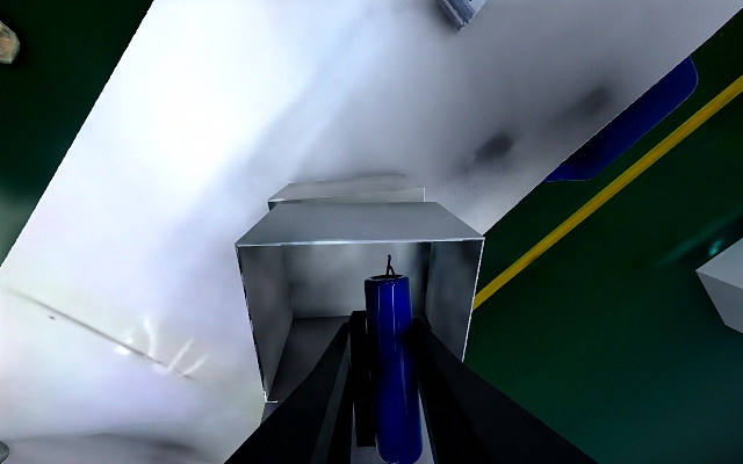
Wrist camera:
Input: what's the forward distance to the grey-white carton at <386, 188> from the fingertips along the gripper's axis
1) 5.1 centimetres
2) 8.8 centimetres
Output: 2
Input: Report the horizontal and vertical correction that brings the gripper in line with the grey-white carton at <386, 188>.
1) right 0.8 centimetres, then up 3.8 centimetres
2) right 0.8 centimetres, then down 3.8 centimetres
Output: 1
